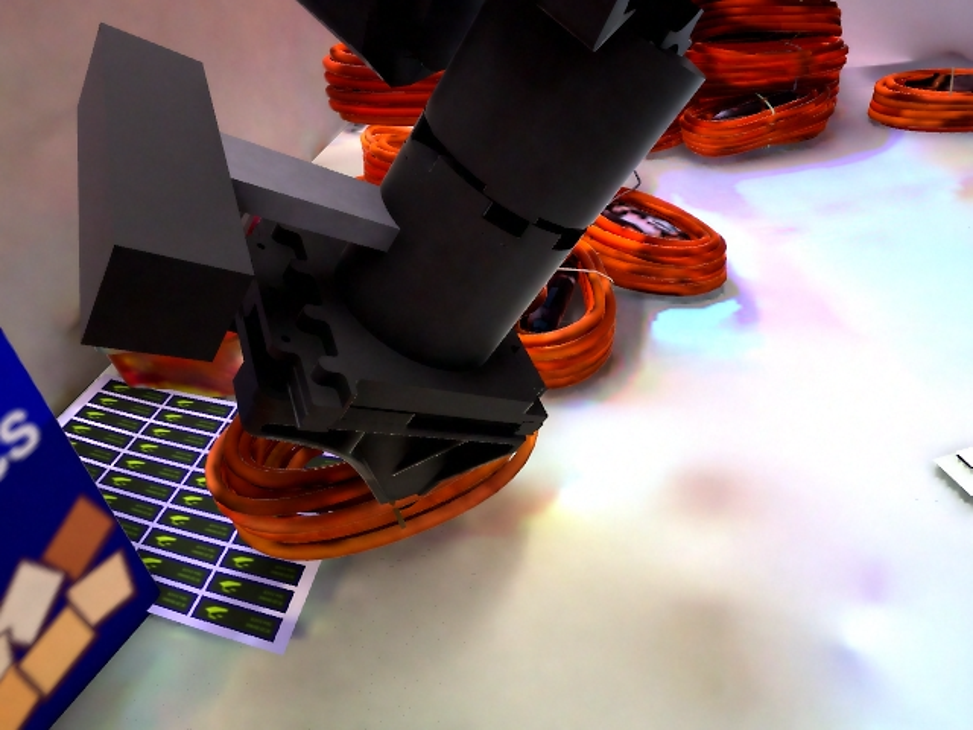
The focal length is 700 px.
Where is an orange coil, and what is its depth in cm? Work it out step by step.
Pixel: (713, 128)
Opposite edges: (682, 135), (834, 105)
Apparent span = √((834 - 682)² + (135 - 105)²) = 155 px
True span ≈ 15.1 cm
Distance = focal length · true span / apparent span = 700 · 15.1 / 155 = 68.2 cm
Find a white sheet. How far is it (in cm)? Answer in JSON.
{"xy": [947, 463], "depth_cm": 34.7}
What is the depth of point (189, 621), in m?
0.342
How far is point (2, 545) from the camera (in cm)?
28.7
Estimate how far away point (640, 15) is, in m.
0.153
